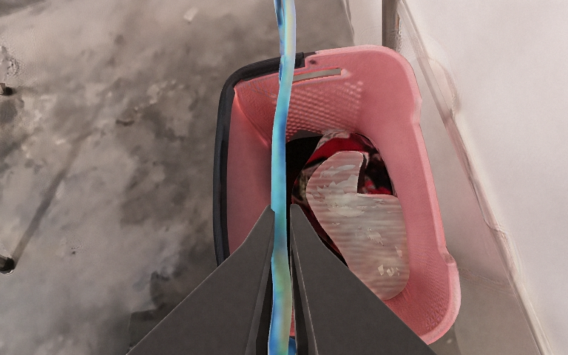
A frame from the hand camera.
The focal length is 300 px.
Q1. how far between the light blue hanger at pixel (x=280, y=290) and the crumpled whitish cloth at pixel (x=328, y=196)
In centimetres, please. Tell me briefly.
A1. 49.5 cm or so.

Q2. How far off is point (x=423, y=146) from whoever took this picture? In centimetres, please. Tell me briefly.
A2. Maybe 41.8 cm.

Q3. So how far away from us is the pink laundry basket at pixel (x=350, y=99) in this picture? In centimetres, please. Tell me briefly.
A3. About 55.9 cm.

